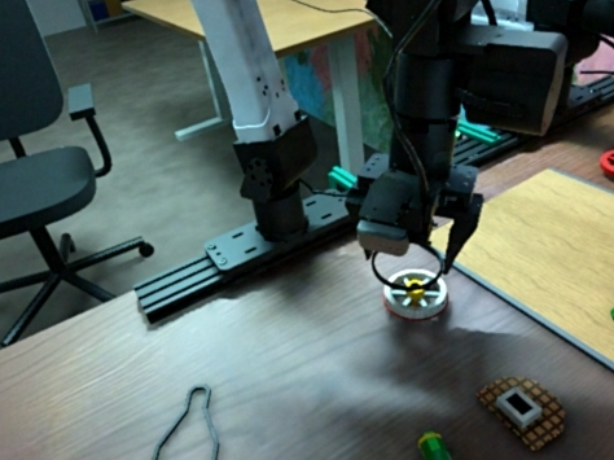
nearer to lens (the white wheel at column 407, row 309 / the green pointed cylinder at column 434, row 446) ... green pointed cylinder
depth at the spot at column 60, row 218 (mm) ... 1497
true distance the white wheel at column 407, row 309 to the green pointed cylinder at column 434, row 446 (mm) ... 150
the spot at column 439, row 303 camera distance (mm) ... 525
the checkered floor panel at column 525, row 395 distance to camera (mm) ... 435
